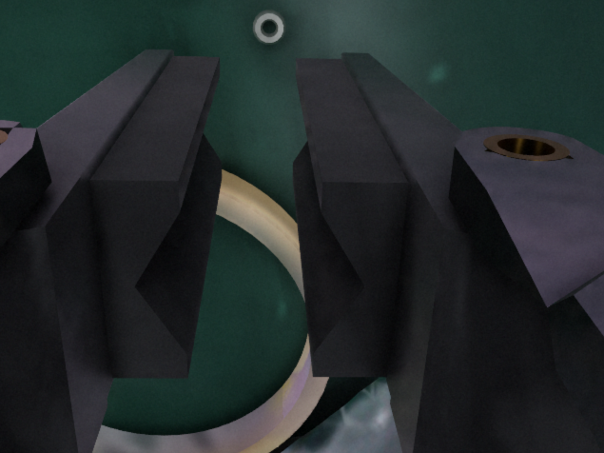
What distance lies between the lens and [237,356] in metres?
0.169

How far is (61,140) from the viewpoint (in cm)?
6.1

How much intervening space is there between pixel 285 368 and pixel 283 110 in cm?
7.0

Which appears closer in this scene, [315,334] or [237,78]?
[315,334]

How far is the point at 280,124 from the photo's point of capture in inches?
5.59

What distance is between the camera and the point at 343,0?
131mm

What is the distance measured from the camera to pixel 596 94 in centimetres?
14.3

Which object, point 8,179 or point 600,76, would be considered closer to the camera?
point 8,179

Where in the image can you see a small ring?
(278,19)

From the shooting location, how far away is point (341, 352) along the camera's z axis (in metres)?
0.064

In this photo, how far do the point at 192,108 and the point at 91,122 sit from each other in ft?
0.044

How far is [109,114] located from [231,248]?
3.43 inches

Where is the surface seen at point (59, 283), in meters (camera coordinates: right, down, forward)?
(-0.018, 0.004, 0.047)

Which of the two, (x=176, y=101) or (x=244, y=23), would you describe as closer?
(x=176, y=101)

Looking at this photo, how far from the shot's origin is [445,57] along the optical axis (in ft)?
0.451

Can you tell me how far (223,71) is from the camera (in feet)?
0.448

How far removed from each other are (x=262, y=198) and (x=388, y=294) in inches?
3.35

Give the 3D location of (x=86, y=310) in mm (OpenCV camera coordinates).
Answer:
(-18, 7, 54)
